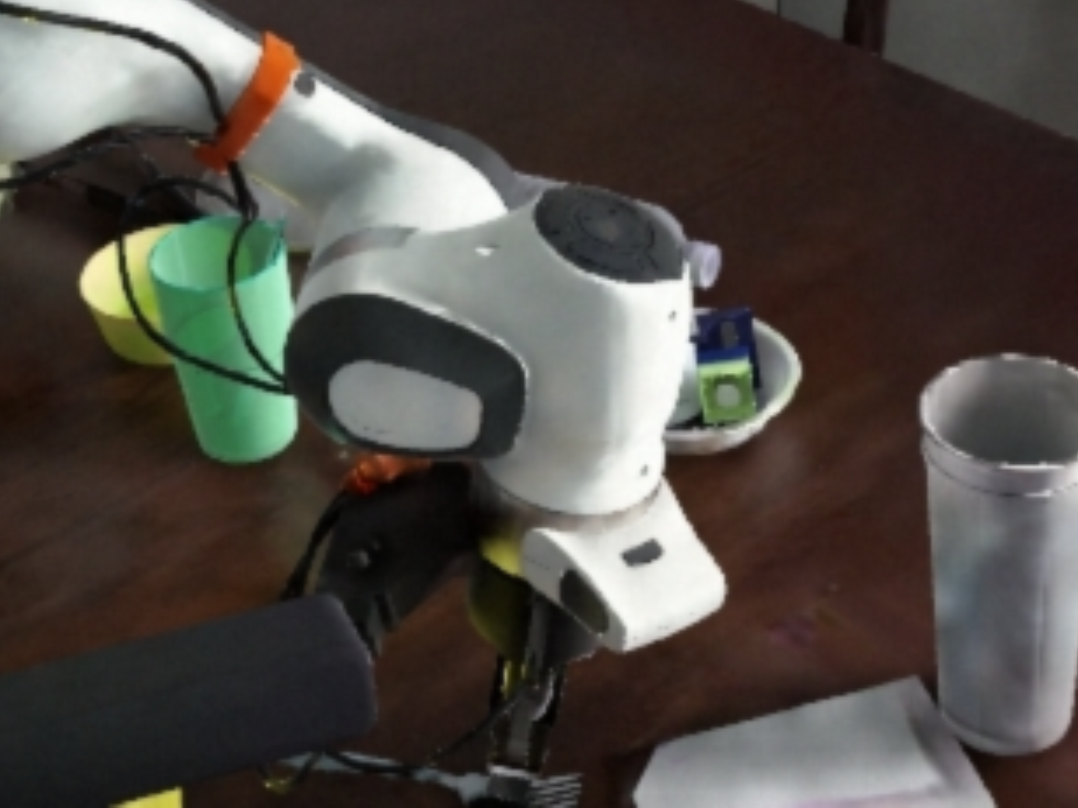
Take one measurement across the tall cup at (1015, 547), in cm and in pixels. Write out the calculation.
True size ≈ 20.9 cm
Opposite edges: (1015, 357), (1015, 755)
Apparent size = 755 - 357 = 398 px
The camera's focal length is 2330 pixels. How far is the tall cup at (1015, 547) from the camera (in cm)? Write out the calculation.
Distance from the camera = focal length × true size / apparent size = 2330 × 20.9 / 398 = 122.4 cm
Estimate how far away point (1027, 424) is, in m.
1.179
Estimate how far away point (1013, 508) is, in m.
1.108
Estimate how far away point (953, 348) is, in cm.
150.8
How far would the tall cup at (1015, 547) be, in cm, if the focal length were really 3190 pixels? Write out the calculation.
Distance from the camera = focal length × true size / apparent size = 3190 × 20.9 / 398 = 167.5 cm
